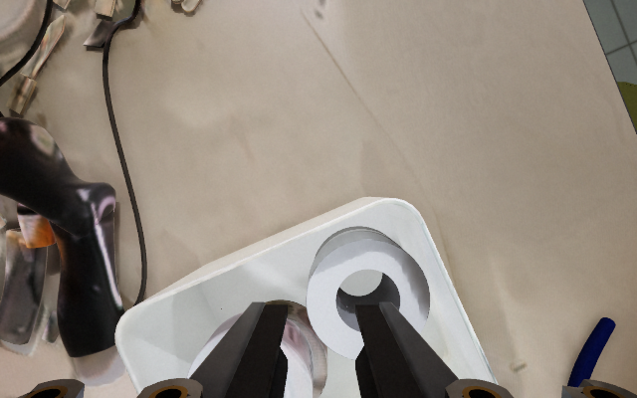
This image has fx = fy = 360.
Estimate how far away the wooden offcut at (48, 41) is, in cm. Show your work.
True size ≈ 4.1 cm
Edges: (28, 76), (64, 15)
Size in pixels = √((64 − 28)² + (76 − 15)²) = 71 px
Depth = focal length × true size / size in pixels = 360 × 4.1 / 71 = 20.8 cm
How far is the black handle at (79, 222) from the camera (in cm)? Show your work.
True size ≈ 5.1 cm
Edges: (26, 245), (115, 207)
Size in pixels = √((115 − 26)² + (245 − 207)²) = 97 px
Depth = focal length × true size / size in pixels = 360 × 5.1 / 97 = 18.9 cm
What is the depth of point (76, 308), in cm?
19.2
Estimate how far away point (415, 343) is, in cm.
8.8
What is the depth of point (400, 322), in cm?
10.2
